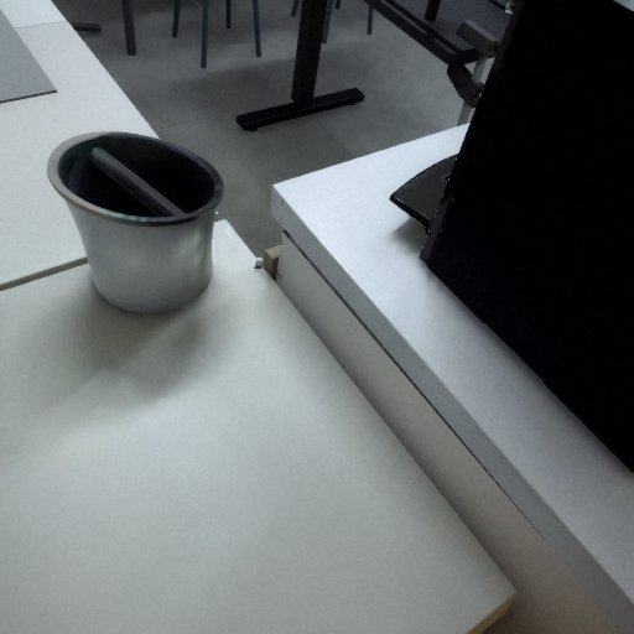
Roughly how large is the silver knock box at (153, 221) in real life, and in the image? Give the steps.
Real span ~ 21.7 cm
Edges: (114, 131), (189, 302)
Apparent span = sqrt((189 - 114)**2 + (302 - 131)**2) = 187 px
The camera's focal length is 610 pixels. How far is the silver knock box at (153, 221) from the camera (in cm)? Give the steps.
Distance from the camera = focal length * real span / apparent span = 610 * 21.7 / 187 = 70.8 cm
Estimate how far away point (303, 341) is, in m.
0.75
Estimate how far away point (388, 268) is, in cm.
66.5
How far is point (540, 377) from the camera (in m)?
0.59
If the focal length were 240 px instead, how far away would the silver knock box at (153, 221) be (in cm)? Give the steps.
Distance from the camera = focal length * real span / apparent span = 240 * 21.7 / 187 = 27.9 cm
